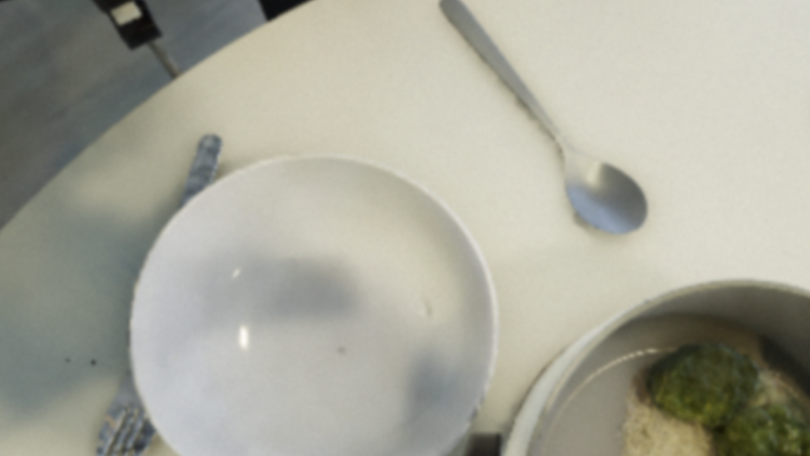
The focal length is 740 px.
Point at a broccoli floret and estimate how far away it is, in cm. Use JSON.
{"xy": [719, 372], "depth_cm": 39.0}
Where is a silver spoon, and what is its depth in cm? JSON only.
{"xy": [598, 197], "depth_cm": 44.5}
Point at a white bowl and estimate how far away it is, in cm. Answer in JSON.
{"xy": [272, 327], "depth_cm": 40.7}
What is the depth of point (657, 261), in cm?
44.7
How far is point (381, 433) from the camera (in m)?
0.400
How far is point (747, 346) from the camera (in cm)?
41.6
